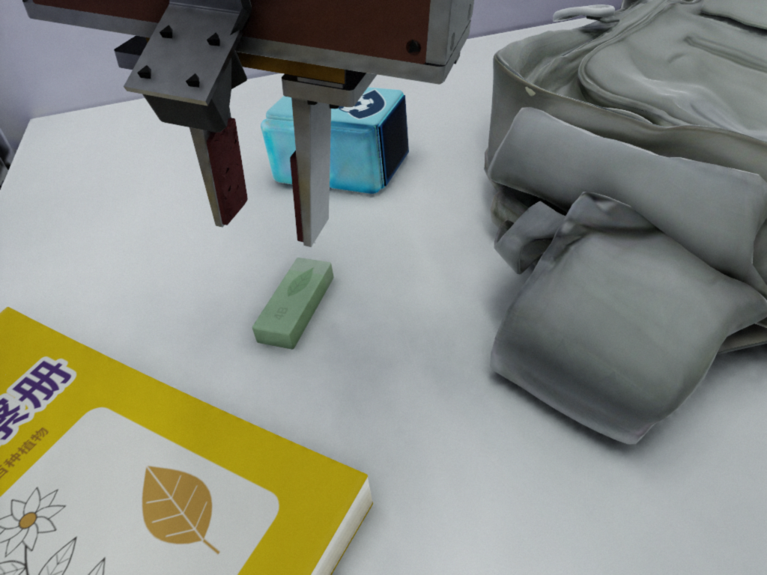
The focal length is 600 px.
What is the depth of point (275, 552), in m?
0.200
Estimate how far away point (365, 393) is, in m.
0.269
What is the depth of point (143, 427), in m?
0.244
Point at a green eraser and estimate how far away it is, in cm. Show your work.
Location: (305, 281)
Edges: (274, 291), (313, 313)
Apparent size = √((313 - 274)² + (313 - 291)²) = 45 px
Real size ≈ 2.3 cm
Distance from the camera = focal length × real size / apparent size = 600 × 2.3 / 45 = 30.7 cm
